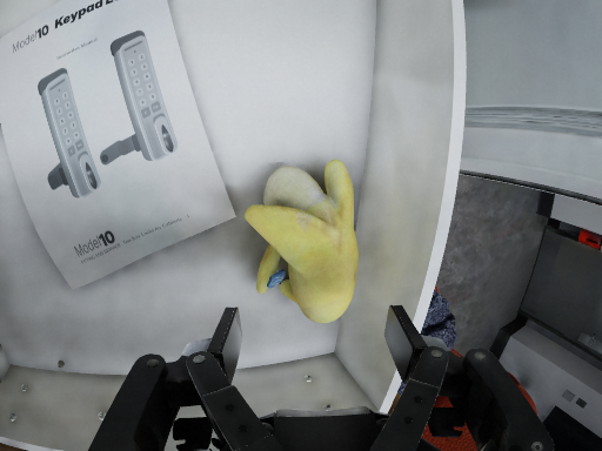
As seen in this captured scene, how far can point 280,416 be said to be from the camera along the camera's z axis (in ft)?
0.245

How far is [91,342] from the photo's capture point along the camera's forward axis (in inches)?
7.22

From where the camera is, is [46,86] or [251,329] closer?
[46,86]

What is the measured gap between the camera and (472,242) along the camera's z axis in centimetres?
150.5

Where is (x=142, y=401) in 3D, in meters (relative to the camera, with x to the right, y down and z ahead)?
(-0.053, 0.059, 0.069)

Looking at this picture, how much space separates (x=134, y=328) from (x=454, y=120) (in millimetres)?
286

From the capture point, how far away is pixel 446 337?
2.169 feet

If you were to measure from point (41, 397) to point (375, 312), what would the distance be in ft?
1.045

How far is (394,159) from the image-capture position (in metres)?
0.198

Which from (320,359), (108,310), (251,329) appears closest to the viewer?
(108,310)

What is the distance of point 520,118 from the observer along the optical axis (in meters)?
0.191

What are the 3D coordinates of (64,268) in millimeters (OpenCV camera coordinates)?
(-180, 33, 156)

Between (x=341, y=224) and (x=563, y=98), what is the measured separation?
22.4 cm

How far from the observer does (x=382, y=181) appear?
21.3cm

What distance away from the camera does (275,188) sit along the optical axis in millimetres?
181

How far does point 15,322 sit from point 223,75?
28.7 centimetres
